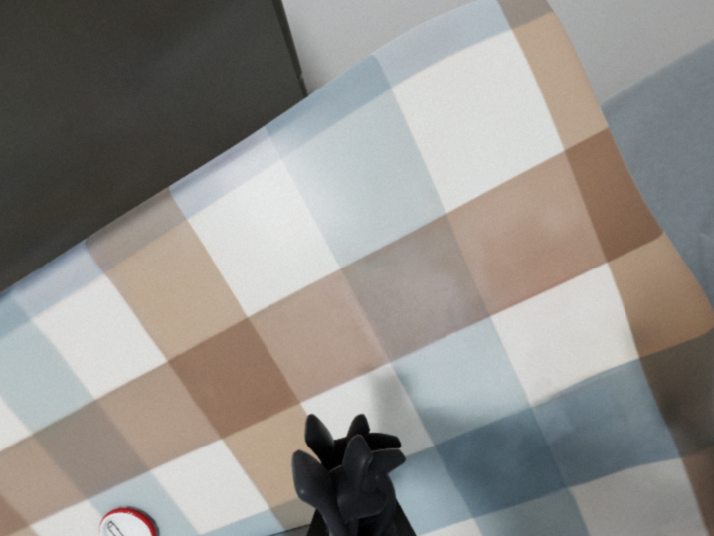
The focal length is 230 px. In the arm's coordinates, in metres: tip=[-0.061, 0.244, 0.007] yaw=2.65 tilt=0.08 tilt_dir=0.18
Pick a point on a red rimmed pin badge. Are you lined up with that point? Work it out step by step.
Red rimmed pin badge: at (116, 528)
Going straight down, the gripper lands at: (354, 380)
Error right in the image ≈ -0.180 m
Error up in the image ≈ -0.130 m
Image right, in the arm's axes = (cos(yaw), sin(yaw)) = (cos(2.65), sin(2.65)) = (-0.882, 0.472)
Image up, in the arm's axes = (-sin(yaw), cos(yaw)) = (-0.472, -0.882)
Move = error right × image right + error up × image up = -0.180 × (-0.882, 0.472) + (-0.130) × (-0.472, -0.882) = (0.220, 0.030) m
Goal = tip + move = (-0.061, 0.244) + (0.220, 0.030) = (0.159, 0.274) m
Length of the move = √(0.220² + 0.030²) = 0.222 m
Lined up (within 0.02 m)? 0.222 ≥ 0.02, so no
